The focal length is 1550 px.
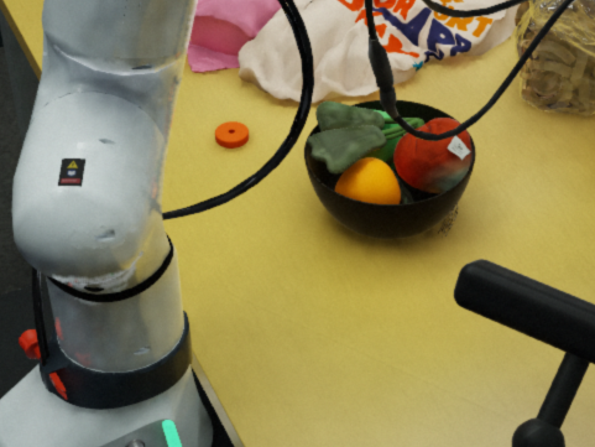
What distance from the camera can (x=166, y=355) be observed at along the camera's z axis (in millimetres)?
1315

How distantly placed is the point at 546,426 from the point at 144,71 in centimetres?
39.9

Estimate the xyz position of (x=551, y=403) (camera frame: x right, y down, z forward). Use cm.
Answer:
(15.3, 10.8, 93.3)

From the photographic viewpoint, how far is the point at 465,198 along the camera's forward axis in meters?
1.574

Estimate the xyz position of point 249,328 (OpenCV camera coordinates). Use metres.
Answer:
(-0.045, 0.098, 1.442)

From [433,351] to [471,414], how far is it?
0.083 metres

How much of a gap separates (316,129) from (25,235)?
496 mm

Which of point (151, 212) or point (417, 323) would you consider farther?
point (417, 323)

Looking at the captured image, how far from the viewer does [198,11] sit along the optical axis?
5.715 ft

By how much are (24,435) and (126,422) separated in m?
0.091

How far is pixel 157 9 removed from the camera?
1.080 meters

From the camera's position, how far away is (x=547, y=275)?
1484 mm

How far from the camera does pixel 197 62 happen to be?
5.801 ft

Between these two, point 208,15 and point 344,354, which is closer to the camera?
point 344,354

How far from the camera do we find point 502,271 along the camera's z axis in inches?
37.84

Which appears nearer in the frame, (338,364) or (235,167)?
(338,364)

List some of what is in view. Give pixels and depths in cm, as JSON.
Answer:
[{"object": "orange ring disc", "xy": [223, 136], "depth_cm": 164.7}]

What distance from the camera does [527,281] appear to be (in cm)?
95.4
